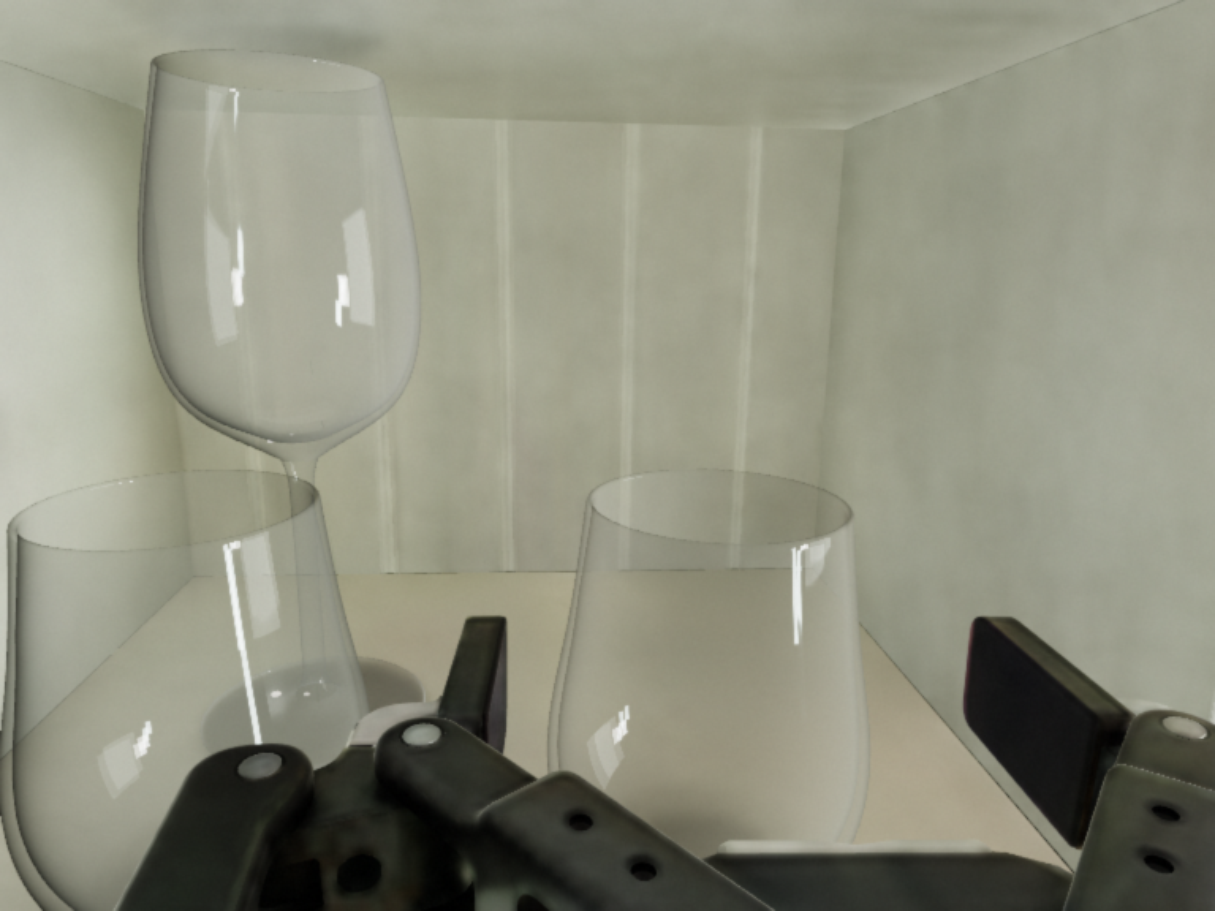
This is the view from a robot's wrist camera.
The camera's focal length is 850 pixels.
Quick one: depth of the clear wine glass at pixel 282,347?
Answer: 257 mm
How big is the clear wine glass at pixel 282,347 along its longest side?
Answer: 125 mm
